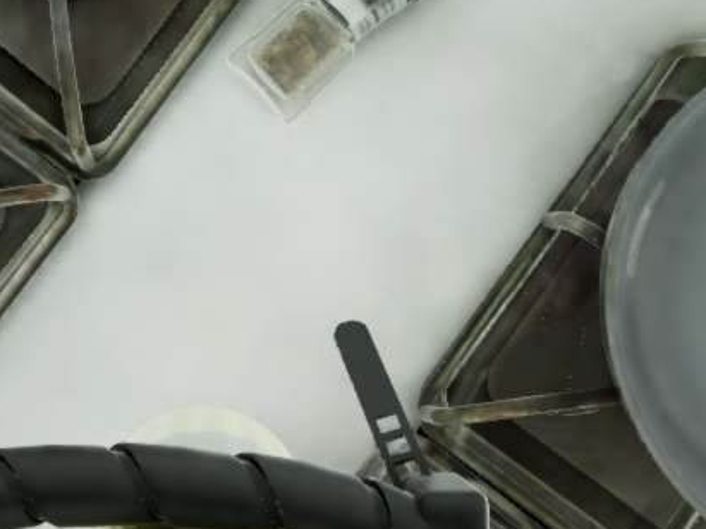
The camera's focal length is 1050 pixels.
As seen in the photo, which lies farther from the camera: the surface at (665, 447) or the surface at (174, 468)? The surface at (665, 447).
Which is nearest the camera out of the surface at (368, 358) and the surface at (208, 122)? The surface at (368, 358).
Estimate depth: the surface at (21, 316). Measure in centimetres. 45.9 centimetres.
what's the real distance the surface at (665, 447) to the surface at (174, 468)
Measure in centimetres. 31.8 centimetres.
